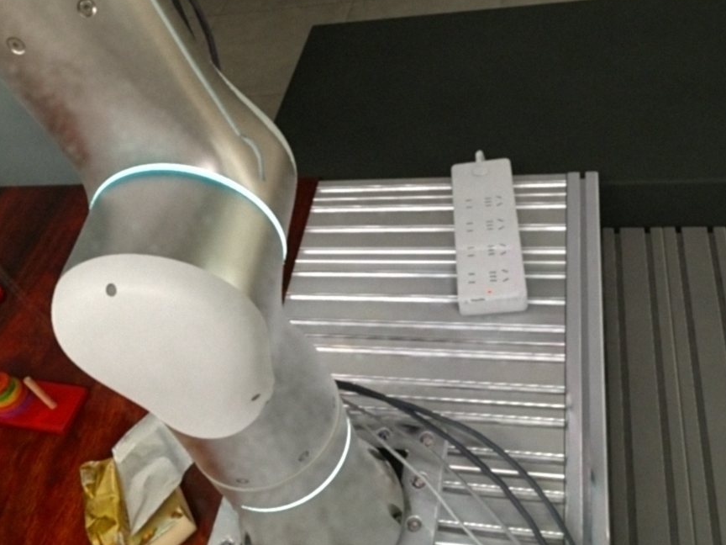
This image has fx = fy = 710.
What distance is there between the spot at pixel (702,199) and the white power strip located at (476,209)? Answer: 13.7 inches
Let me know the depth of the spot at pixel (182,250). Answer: 14.6 inches
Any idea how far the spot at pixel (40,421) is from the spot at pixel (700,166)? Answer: 36.9 inches
